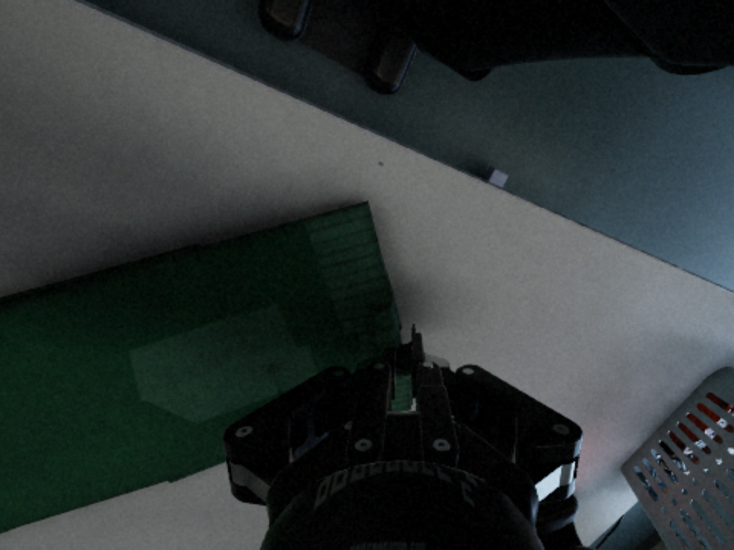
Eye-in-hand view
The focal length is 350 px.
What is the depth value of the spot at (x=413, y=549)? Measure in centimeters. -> 6.2 cm
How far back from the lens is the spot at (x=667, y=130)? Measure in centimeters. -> 107.8 cm
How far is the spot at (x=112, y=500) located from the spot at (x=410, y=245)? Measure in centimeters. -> 26.1 cm
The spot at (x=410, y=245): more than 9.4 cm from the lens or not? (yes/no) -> yes
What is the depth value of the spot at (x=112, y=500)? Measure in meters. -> 0.257 m
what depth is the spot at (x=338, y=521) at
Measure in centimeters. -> 7.2 cm
